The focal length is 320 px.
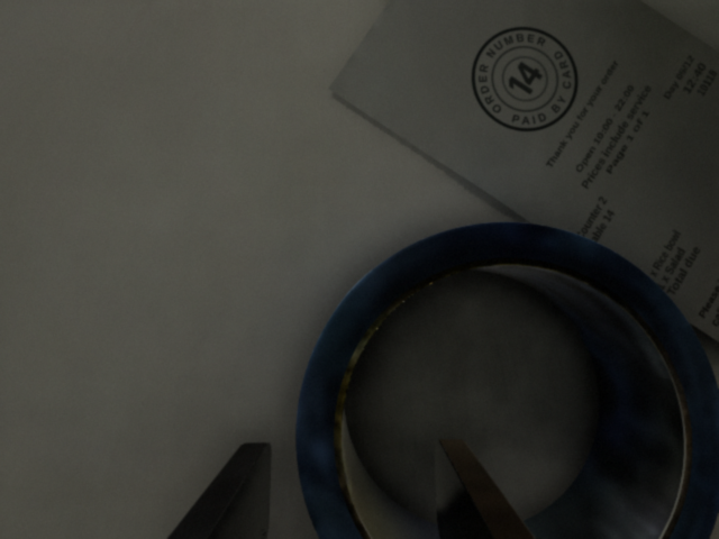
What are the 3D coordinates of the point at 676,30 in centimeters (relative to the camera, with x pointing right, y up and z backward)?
(10.0, 7.5, -10.2)

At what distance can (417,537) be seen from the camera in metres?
0.084

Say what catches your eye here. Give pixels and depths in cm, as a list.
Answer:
- blue ring (662, 498): 7.3 cm

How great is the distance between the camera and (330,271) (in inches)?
3.81

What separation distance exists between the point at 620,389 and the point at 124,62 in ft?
0.561

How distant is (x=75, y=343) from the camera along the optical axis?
9.4 centimetres

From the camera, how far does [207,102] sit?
9.8 centimetres

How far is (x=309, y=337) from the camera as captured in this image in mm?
96

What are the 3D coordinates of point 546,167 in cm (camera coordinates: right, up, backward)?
(5.7, 3.1, -9.9)

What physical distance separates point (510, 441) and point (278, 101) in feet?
0.404

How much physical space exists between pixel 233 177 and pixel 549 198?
0.096 m

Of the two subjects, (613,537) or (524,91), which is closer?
(613,537)

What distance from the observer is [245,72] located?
99 mm

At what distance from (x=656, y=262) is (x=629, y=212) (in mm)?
16

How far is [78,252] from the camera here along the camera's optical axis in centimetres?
9.5

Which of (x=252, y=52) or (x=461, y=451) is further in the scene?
(x=252, y=52)

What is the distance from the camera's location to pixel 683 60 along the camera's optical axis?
4.00 inches
